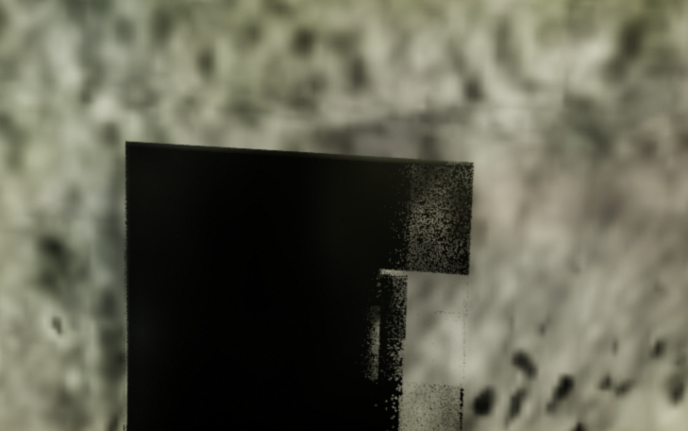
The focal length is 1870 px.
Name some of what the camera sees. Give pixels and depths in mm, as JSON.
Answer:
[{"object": "black rectangular block", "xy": [204, 333], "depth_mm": 376}]

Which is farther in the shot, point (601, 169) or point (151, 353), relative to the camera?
point (151, 353)

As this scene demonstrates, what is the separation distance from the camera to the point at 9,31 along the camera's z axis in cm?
37.1

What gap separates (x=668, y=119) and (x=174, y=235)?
0.328ft

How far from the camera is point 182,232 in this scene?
0.373m

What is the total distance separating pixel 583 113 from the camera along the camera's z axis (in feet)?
1.160

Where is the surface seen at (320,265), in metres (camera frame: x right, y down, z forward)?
(-0.005, 0.010, 0.369)

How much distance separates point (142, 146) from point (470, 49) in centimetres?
6.8

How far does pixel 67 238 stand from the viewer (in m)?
0.377

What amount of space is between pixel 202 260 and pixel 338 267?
0.028 meters

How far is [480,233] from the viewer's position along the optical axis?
362mm

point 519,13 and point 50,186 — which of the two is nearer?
point 519,13

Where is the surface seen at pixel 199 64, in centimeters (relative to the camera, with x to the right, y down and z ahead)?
(-2.8, -2.9, 36.5)

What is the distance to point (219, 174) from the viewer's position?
369 mm

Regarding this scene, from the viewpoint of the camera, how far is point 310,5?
14.13 inches

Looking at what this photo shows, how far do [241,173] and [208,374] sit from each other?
0.138 feet

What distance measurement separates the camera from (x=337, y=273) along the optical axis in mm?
368
